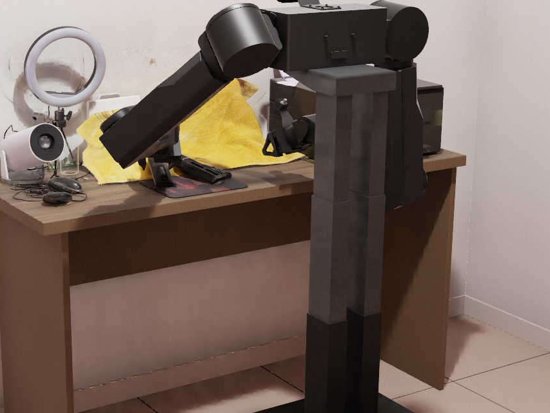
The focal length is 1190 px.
viewer distance to the white projector at (20,154) - 9.8 ft
distance from camera to the black wired mouse at (72,187) - 9.7 ft
measured depth of the black remote at (209,177) - 10.1 ft
camera-to-ring light at (42,42) distance - 9.9 ft
farther target (the clear container at (72,150), the point at (407,51)) - the clear container at (72,150)
distance from camera to the point at (493,194) - 13.4 ft
nearer item, the point at (285,239) vs the point at (356,84) - the point at (356,84)
